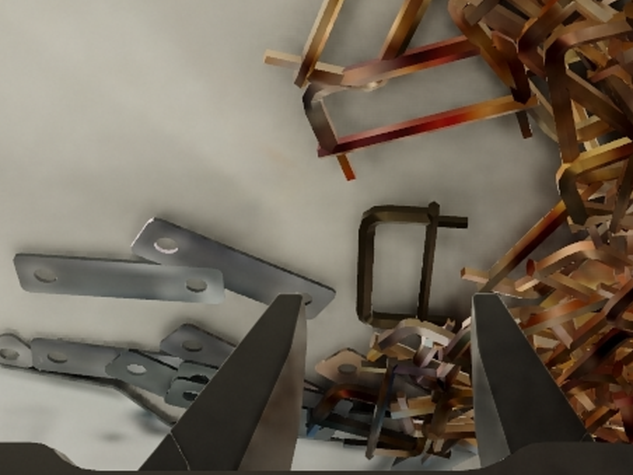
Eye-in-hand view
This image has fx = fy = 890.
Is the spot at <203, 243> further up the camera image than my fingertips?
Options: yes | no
yes
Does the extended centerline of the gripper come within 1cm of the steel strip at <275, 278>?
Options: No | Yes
No
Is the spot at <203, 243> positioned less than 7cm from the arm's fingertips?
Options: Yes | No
Yes
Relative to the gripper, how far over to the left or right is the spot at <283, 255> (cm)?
left: 1.9cm
